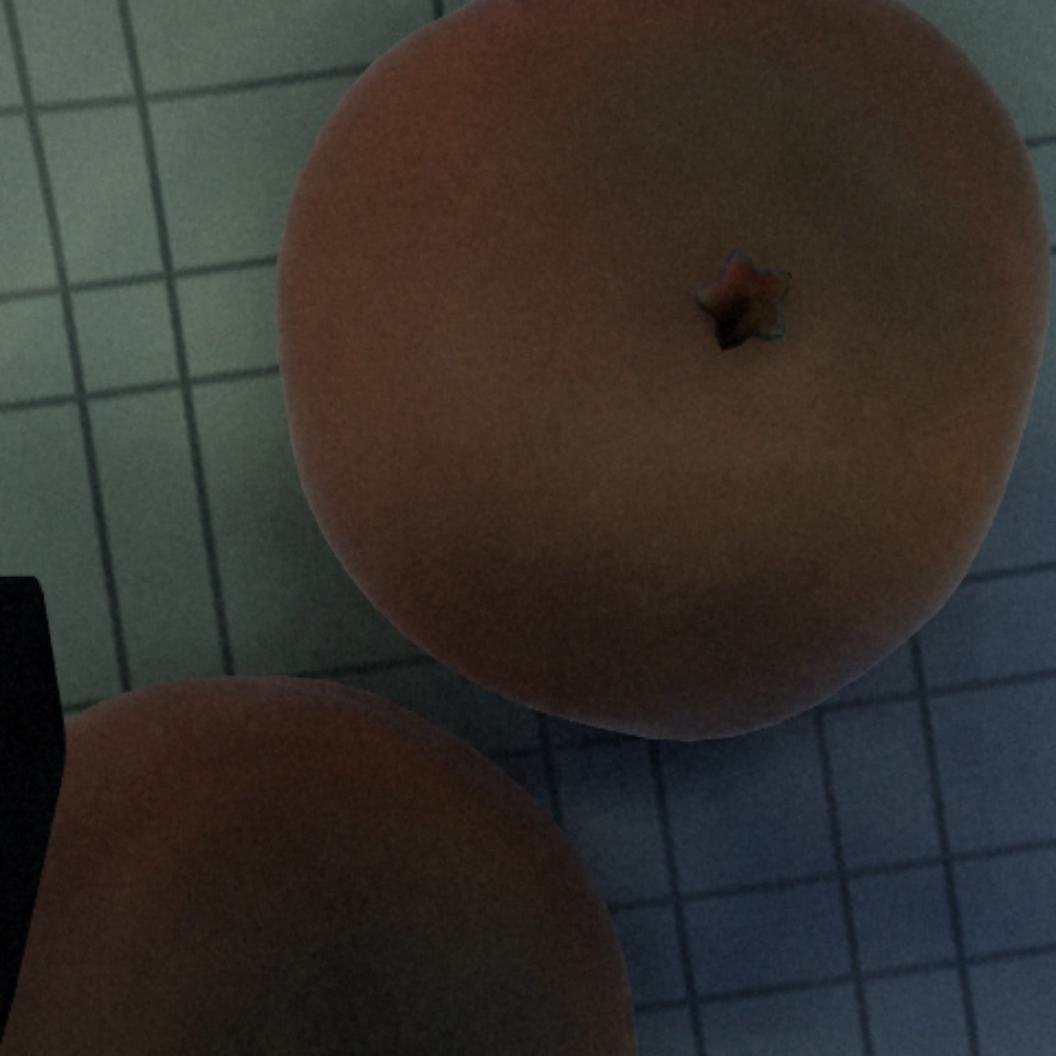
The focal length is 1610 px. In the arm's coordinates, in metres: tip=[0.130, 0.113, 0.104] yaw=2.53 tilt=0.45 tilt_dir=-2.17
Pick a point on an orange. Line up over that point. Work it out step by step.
Orange: at (601, 260)
Spot straight below the gripper: (666, 624)
Offset right in the picture: about -0.006 m
Offset up in the picture: about 0.029 m
Picture right, in the arm's axes = (cos(yaw), sin(yaw)) = (cos(2.53), sin(2.53)) = (-0.819, 0.574)
Picture up, in the arm's axes = (-sin(yaw), cos(yaw)) = (-0.574, -0.819)
Move = offset right * picture right + offset up * picture up = -0.006 * (-0.819, 0.574) + 0.029 * (-0.574, -0.819) = (-0.012, -0.027) m
New position = tip + move = (0.130, 0.113) + (-0.012, -0.027) = (0.118, 0.086) m
Distance to move = sqrt((-0.012)^2 + (-0.027)^2) = 0.030 m
Lined up already (within 0.02 m)? 0.030 >= 0.02, so no
